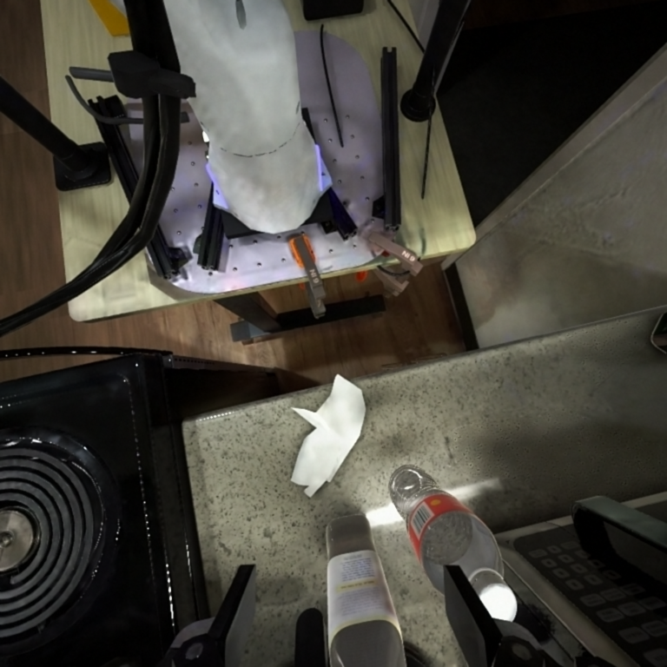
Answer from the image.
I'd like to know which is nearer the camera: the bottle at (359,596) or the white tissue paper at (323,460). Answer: bottle
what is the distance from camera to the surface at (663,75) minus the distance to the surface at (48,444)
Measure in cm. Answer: 13.4
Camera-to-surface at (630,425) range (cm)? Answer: 40.2
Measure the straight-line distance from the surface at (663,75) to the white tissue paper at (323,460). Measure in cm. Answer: 83.2
